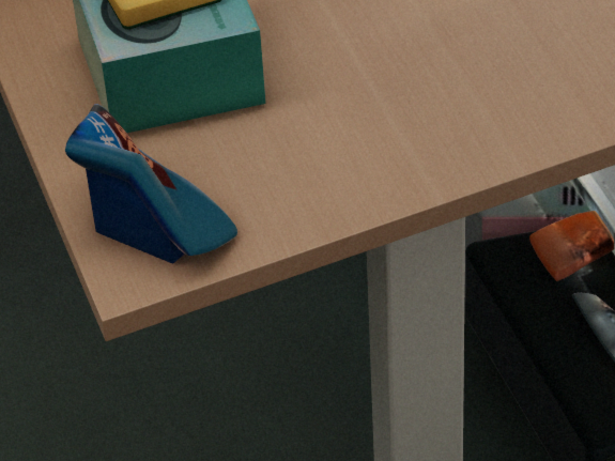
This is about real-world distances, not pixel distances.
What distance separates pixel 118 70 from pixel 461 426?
1.966ft

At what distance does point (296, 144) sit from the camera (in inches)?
81.22

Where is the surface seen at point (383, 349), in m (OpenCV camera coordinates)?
(0.078, 0.122, 2.252)

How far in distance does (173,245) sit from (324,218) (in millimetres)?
143

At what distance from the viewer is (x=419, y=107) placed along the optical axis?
209.2cm

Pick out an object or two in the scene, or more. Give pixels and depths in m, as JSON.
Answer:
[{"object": "blue snack bag", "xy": [117, 185], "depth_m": 1.934}]

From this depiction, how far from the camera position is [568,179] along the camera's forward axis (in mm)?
2048

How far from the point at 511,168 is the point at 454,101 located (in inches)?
4.23

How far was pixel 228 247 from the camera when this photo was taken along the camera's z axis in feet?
6.465

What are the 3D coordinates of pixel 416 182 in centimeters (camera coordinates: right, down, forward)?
(10.0, -4.4, 201.9)

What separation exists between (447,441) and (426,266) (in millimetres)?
282

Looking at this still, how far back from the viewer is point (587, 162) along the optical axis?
2043 mm

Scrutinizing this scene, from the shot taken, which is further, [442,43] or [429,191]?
[442,43]

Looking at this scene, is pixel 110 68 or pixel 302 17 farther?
pixel 302 17

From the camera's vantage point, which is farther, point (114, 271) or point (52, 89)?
point (52, 89)

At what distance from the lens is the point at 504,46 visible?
7.053ft

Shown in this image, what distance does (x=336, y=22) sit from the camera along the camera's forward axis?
218.7cm

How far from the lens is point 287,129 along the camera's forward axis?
2078 mm
